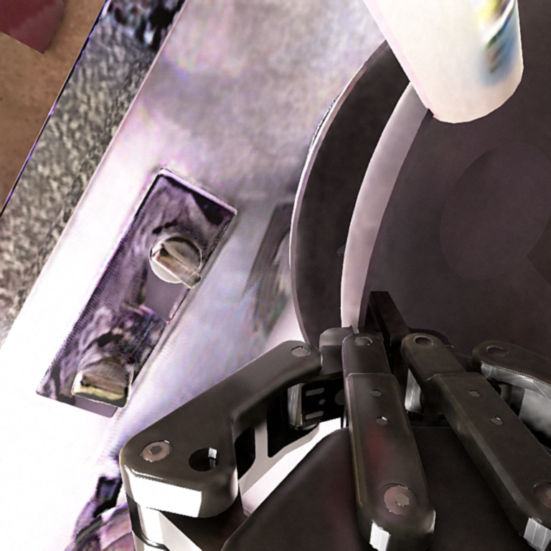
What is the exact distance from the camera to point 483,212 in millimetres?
266

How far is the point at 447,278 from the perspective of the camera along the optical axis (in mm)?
276

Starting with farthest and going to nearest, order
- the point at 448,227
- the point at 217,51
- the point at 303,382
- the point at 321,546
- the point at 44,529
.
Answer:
the point at 44,529, the point at 217,51, the point at 448,227, the point at 303,382, the point at 321,546

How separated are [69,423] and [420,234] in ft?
1.062

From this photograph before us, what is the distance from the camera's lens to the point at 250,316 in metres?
0.376

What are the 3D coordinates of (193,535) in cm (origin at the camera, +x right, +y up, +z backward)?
(-1.5, -4.7, -7.7)

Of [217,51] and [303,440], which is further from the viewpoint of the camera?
[217,51]

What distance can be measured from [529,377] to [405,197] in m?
0.145

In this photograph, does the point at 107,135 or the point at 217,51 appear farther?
the point at 107,135

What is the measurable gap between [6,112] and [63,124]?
0.787m

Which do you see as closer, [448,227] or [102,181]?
[448,227]

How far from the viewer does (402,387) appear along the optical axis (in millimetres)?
127

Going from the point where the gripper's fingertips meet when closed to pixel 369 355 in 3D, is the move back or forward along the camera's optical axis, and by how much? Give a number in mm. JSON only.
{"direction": "back", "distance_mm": 53}

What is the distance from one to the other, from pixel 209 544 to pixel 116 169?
0.282m

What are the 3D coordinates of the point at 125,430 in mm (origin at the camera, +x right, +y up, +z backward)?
(-135, -139, -386)

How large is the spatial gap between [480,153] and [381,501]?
9.12 inches

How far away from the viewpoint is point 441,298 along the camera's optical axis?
280mm

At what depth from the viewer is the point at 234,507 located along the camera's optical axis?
83 millimetres

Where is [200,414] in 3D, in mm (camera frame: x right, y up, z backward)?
(-16, -30, -95)

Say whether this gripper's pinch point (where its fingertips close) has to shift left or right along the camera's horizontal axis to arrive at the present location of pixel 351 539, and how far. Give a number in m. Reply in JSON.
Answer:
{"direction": "left", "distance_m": 0.023}

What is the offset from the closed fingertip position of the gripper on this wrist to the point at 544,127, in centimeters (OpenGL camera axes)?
(12.4, 10.3, -8.5)

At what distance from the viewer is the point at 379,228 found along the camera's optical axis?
4.92 inches

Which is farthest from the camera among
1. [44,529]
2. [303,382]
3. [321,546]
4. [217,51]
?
[44,529]

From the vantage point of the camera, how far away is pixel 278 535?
0.231ft

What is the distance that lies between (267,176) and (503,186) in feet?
0.538

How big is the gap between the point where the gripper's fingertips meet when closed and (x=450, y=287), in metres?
0.135

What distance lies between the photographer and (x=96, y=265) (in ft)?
1.077
